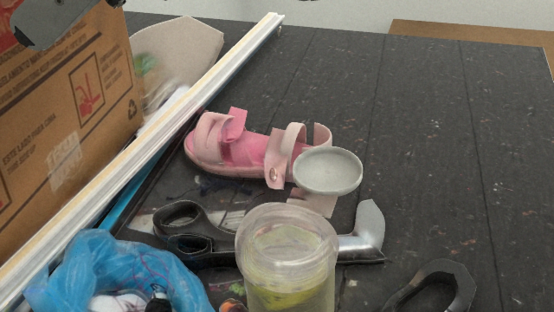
Prompt: Is the pink sandal at pixel column 215, row 149 in front of the translucent plastic jar at pixel column 293, row 243, as seen from the camera?
Response: No

Prompt: Range to point column 362, row 50? Measure in millimetres. Leave out the unit.
Response: 726

Prompt: How far away from the viewer does the long white bar at pixel column 168, row 125 sit? Measure in millimetres. Leave out the unit.
Response: 503

Prompt: Can you tell how far point column 128, row 148 is from the camera? Measure in millimetres. Leave out the unit.
Response: 462

